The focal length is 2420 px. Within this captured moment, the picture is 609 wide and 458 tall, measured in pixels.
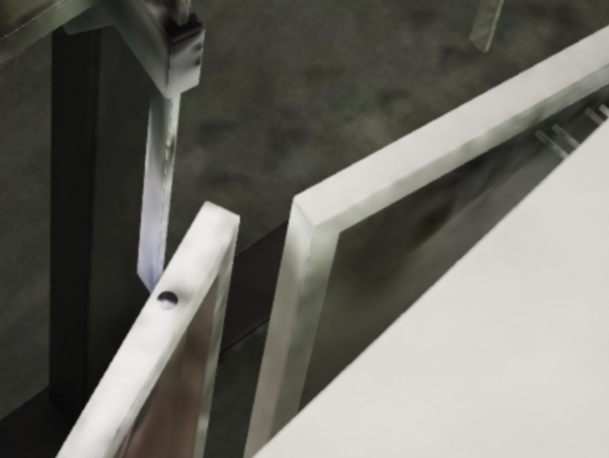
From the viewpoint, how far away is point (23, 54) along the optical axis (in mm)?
2388

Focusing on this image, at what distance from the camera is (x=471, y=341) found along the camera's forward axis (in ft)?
3.667

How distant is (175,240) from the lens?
2309 mm

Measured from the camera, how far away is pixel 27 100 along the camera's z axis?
2364 millimetres

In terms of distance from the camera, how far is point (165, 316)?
1.178 m

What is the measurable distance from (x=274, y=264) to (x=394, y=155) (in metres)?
0.982

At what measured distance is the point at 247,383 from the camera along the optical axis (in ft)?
7.376

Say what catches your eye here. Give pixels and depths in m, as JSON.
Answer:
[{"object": "cabinet door", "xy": [185, 322], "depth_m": 1.192}]

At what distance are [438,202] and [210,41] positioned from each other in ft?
3.640

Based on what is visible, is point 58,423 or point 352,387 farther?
point 58,423

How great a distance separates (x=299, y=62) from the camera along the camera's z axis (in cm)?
241.4

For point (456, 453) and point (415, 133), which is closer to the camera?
point (456, 453)

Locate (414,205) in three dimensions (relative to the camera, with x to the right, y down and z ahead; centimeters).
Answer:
(6.0, -1.3, 131.4)

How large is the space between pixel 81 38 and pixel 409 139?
1.255 ft

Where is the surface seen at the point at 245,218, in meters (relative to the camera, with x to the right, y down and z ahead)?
(-0.056, -0.010, 2.328)

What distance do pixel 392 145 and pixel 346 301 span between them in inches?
6.51

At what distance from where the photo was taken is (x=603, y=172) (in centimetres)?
116.6

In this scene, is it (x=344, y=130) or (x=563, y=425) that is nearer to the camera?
(x=563, y=425)
